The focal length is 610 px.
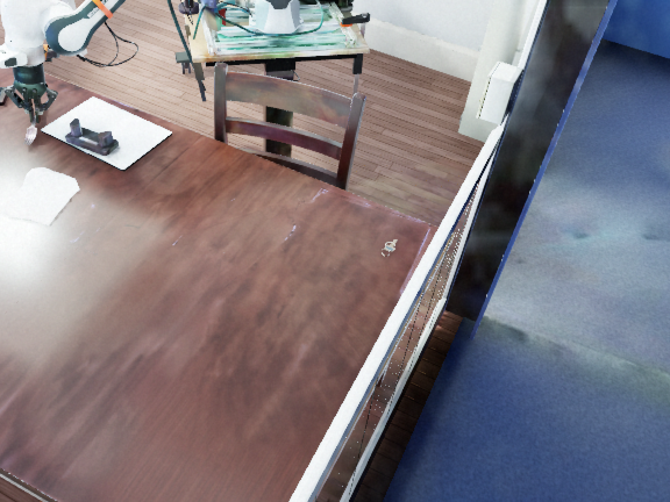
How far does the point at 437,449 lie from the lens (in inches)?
78.39

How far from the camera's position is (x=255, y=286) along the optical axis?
1432 mm

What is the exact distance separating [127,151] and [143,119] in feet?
0.526

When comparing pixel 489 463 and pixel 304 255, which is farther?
pixel 489 463

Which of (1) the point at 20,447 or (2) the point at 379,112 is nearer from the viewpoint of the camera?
(1) the point at 20,447

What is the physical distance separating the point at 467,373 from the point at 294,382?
108.7 cm

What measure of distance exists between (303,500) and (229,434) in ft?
0.943

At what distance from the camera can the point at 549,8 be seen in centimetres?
146.5

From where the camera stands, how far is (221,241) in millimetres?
1519

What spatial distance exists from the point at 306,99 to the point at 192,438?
94.6cm

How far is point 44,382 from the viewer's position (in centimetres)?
123.4

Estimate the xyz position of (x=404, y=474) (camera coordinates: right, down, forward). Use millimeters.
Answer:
(219, 706, 1927)

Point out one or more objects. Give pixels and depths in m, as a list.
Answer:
- white board (101,135): 1.667 m
- chair (329,109): 1.670 m
- wall switch box (500,94): 1.351 m
- white sheet (41,207): 1.545 m

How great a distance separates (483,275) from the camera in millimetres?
2162

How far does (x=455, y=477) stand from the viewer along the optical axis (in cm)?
193.3

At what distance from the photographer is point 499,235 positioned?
6.576 ft

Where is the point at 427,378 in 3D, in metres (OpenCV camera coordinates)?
(0.330, 0.453, 2.172)

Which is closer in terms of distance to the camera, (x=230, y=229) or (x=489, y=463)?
(x=230, y=229)
